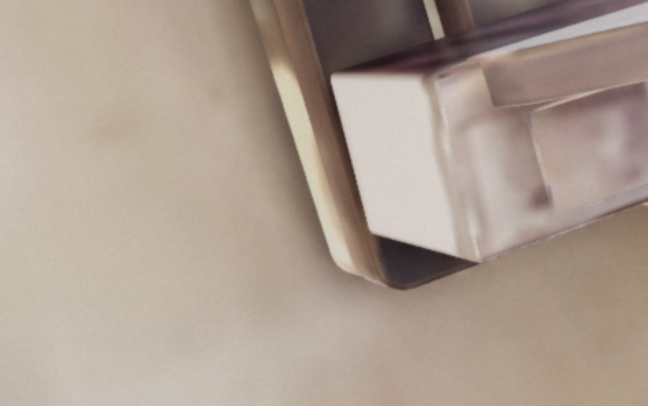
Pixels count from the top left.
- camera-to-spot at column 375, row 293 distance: 157mm
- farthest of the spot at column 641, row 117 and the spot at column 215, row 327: the spot at column 215, row 327
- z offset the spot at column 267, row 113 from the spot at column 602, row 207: 24mm
